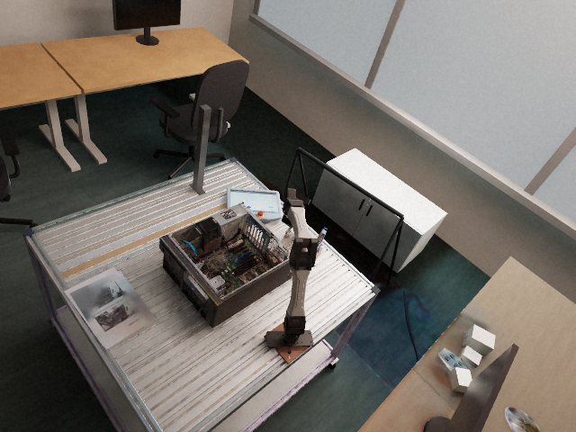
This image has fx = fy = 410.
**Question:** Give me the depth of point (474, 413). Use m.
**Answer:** Around 1.42 meters

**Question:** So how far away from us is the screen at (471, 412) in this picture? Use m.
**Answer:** Around 1.47 meters

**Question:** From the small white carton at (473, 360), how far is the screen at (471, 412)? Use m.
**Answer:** Around 0.55 meters

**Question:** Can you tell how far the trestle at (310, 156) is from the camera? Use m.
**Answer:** Around 3.02 meters

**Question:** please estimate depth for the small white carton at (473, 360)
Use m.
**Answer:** Around 1.96 meters

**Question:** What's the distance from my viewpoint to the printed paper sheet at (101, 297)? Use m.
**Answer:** Around 1.71 meters

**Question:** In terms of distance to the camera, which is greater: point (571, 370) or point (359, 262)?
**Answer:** Point (359, 262)

